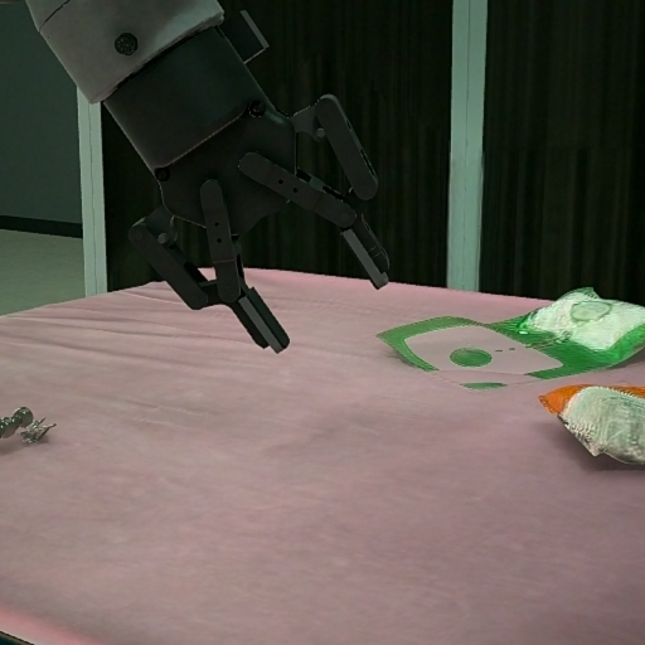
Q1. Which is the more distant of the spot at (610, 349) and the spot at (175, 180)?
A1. The spot at (610, 349)

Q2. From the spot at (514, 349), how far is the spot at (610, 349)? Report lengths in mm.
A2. ~71 mm

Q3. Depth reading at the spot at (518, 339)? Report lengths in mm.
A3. ~1015 mm

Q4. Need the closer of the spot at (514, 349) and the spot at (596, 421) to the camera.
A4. The spot at (596, 421)

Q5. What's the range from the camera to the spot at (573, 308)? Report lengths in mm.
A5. ~1028 mm

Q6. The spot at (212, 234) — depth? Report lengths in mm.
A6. ~704 mm

